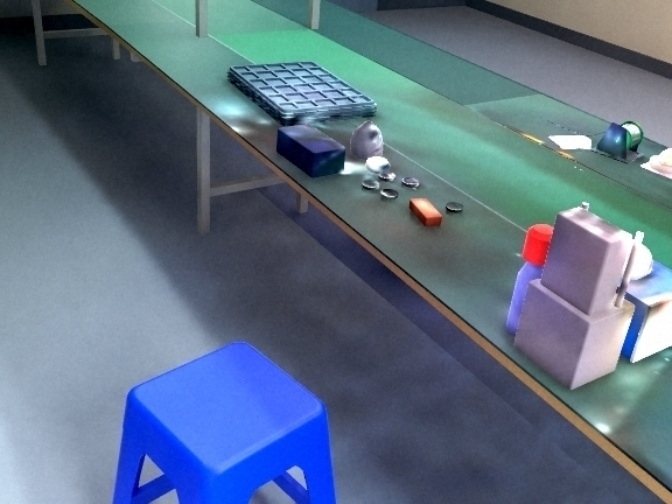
1. Going by depth from the camera, is the grey stepped block at column 579, row 286 the nearer one relative to the trays at column 263, row 85? Return a boolean.
true
2. Give the range difference of the solder reel stand at column 622, row 149 relative to pixel column 590, row 419. Use feet.
2.8 feet
3. closer one? the dark blue case at column 306, row 152 / pixel column 309, row 361
the dark blue case at column 306, row 152
4. Between pixel column 475, row 418 and pixel column 242, row 503, which is at greater depth?
pixel column 475, row 418
